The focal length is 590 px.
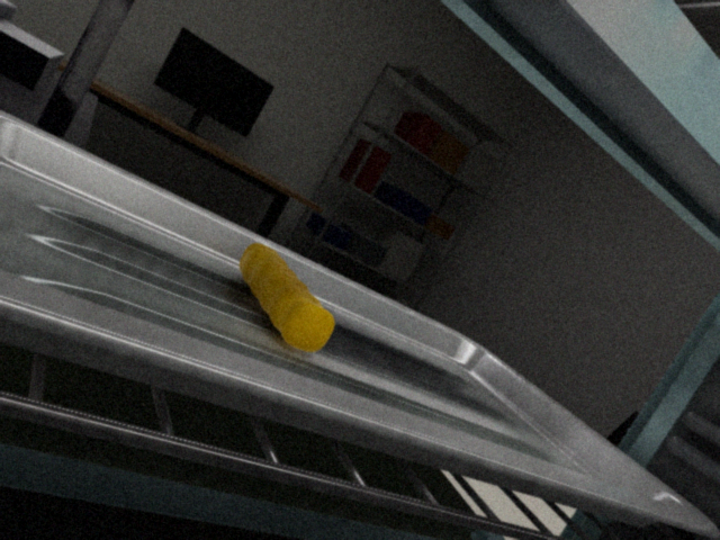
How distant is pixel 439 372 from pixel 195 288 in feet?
0.351

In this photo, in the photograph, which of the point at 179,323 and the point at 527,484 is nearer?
the point at 179,323

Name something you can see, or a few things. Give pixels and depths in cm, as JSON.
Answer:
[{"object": "yellow fry", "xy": [305, 324], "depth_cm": 14.2}]

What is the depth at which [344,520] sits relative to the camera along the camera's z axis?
195 mm

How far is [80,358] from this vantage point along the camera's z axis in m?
0.085

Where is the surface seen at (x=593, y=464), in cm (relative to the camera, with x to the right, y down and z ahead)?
(7.9, 6.6, 20.2)

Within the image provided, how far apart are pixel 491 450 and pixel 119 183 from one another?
133 millimetres

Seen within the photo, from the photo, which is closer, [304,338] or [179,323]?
[179,323]

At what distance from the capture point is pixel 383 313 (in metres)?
0.240

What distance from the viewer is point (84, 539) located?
11.9 cm

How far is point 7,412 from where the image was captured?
7.0 cm

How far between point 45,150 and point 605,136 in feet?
0.502

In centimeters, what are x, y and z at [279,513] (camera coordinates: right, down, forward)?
(-2.4, 7.3, 17.8)

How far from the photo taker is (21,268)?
4.09 inches

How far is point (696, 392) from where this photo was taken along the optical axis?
206 mm

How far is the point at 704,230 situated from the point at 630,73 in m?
0.085

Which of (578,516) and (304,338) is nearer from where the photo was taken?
(304,338)

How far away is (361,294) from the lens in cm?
23.4
